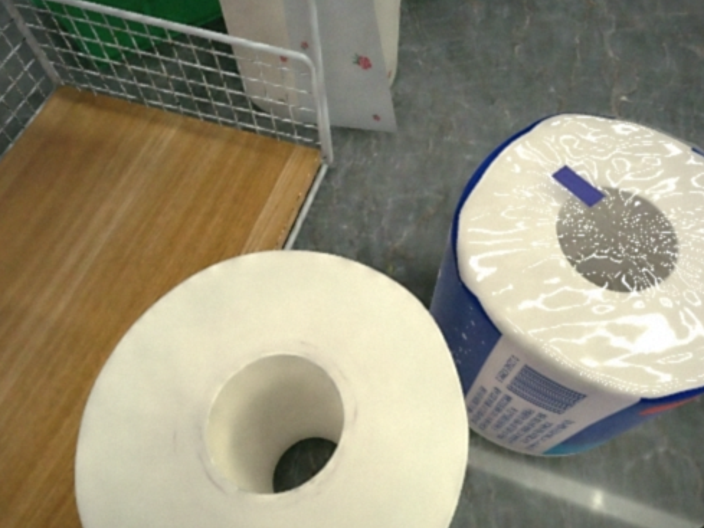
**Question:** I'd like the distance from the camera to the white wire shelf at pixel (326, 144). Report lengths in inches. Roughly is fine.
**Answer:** ~13 inches.

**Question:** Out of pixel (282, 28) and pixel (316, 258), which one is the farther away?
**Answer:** Pixel (282, 28).

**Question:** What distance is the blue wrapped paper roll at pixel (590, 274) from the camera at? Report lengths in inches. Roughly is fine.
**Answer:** ~7 inches.

